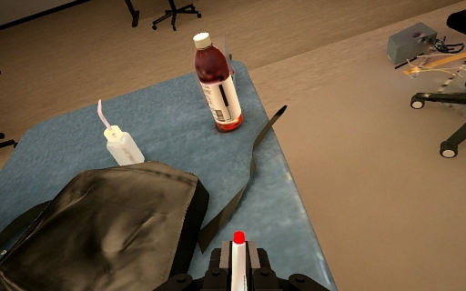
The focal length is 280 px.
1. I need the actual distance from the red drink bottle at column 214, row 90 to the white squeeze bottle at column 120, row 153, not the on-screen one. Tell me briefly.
Just about 9.1 in.
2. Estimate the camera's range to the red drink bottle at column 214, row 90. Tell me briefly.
Estimated at 22.3 in.
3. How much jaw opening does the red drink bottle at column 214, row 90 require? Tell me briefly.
Probably around 2.5 in.
